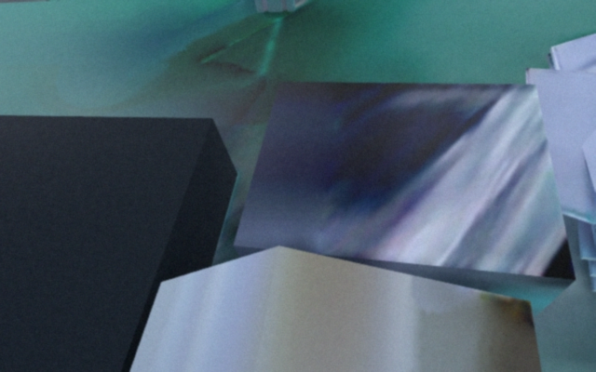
Q: How much distance separates the camera from the spot at pixel (593, 23)?
A) 520mm
B) 256mm
A: A
Q: Can you tell how far the spot at pixel (33, 132) is from the camera?
A) 199mm
B) 415mm
C) 868mm
A: B
Q: Give me the depth of the spot at pixel (19, 12).
A) 748mm
B) 1564mm
C) 3269mm
A: A
